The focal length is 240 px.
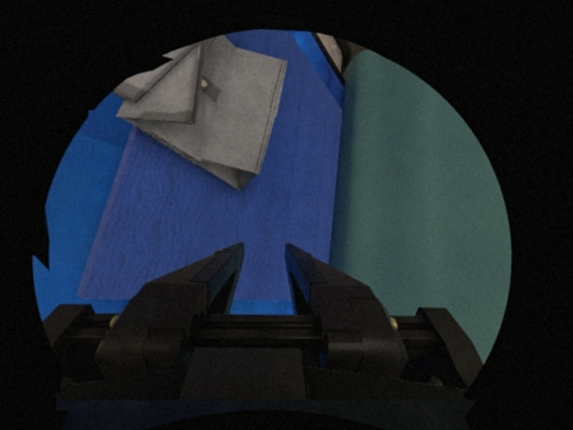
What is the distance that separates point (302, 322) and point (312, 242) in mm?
403

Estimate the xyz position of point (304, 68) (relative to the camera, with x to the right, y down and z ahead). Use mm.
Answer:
(38, -304, 492)

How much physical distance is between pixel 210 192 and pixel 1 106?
0.973ft

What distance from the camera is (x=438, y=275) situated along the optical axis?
52.7 centimetres

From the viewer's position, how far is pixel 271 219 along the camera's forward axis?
38.9cm

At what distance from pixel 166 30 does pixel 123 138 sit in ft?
1.117

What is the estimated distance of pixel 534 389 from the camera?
0.012 m

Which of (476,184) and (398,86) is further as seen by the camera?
(398,86)

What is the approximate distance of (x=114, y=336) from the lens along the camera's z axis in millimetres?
71

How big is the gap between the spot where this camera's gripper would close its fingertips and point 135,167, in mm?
161

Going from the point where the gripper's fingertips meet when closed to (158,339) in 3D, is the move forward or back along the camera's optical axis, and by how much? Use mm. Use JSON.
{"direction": "back", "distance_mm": 96}

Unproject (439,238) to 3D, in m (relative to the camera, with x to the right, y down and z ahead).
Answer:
(0.344, 0.054, 0.541)

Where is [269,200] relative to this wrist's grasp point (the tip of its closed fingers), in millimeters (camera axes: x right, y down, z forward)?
(-12, -45, 219)

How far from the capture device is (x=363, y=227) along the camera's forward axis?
62.5 cm

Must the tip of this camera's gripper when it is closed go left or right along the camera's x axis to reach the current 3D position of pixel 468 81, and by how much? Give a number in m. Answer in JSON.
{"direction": "right", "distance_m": 0.026}

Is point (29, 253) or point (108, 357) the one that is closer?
point (29, 253)

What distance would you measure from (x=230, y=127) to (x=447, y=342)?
0.885 feet

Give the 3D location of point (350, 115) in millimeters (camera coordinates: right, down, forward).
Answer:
(196, -305, 729)

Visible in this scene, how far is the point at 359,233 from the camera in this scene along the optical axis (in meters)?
0.626

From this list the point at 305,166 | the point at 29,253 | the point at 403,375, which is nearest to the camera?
the point at 29,253

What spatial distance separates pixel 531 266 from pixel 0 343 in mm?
27

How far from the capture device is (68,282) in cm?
23.7

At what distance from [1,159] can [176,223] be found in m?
0.270

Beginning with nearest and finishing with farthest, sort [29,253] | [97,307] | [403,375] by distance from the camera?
[29,253] < [403,375] < [97,307]

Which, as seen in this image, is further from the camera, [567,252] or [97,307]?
[97,307]

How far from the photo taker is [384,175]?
2.067 ft

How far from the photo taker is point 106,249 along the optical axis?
20.7cm
